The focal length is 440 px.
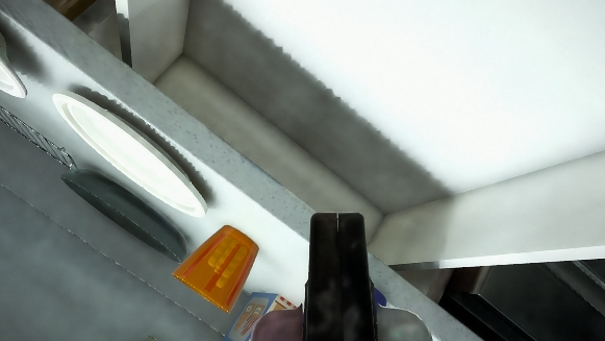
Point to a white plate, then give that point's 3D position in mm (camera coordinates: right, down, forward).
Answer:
[146,168], at (-178, -2, 513)

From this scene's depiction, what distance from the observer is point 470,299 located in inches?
18.00

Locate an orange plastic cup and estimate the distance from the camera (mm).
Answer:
(208, 276), 472 mm

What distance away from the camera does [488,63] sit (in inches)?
13.03

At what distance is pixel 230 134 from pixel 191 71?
3.89 inches

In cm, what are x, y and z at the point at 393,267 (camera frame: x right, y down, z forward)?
(11.0, 11.7, 52.3)

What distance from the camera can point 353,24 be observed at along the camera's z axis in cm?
38.2

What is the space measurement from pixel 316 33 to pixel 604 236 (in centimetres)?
28.9

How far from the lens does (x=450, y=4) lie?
0.31 metres

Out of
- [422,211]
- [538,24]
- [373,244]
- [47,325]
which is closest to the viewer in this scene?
[538,24]

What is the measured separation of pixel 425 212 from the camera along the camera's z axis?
536 mm

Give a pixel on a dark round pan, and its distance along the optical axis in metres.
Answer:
(87,178), 0.709 metres

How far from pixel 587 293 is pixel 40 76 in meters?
0.66

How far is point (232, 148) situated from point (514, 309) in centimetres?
33.0

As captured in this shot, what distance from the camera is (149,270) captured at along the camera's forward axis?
3.060ft

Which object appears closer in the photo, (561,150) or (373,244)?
(561,150)

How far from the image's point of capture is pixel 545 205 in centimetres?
34.7

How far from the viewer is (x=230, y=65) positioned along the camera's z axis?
0.56 m

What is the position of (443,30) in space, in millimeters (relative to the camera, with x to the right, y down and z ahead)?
(107, -106, 333)

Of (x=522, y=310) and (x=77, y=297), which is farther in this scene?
(x=77, y=297)
